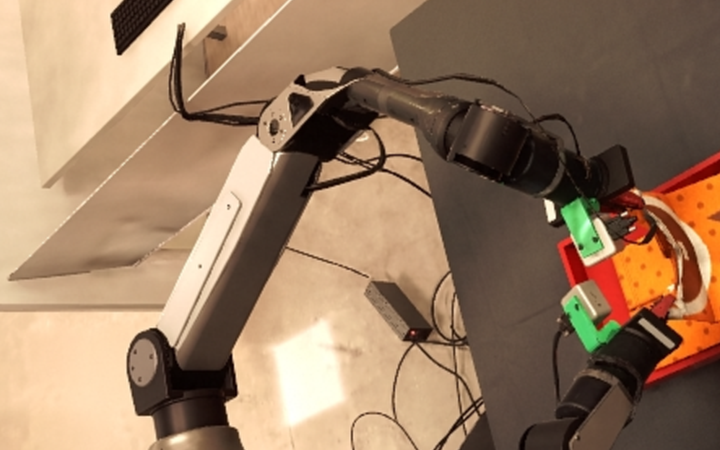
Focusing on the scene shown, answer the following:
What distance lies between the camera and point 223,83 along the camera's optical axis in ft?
7.561

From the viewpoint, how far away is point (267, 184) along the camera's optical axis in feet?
3.769

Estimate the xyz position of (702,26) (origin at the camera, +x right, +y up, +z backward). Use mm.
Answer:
(443, 257, -1273)

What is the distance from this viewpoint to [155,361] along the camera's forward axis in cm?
123.0

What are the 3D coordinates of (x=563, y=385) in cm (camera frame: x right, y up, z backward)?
(28.6, -22.7, -138.5)

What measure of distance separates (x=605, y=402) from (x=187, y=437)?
520mm

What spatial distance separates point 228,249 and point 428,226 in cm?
171.3

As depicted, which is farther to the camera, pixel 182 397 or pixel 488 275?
pixel 488 275

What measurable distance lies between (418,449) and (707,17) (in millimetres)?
1806

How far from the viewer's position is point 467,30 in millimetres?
1586

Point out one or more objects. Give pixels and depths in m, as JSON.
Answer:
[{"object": "keyboard", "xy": [125, 15], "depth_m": 2.678}]

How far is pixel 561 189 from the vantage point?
1.010m

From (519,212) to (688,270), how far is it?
405mm

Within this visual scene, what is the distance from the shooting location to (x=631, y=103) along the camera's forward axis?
1344 millimetres

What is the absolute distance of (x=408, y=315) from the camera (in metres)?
2.784

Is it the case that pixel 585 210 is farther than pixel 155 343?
No

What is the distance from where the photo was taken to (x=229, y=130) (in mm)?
2550

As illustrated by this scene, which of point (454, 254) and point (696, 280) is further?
point (454, 254)
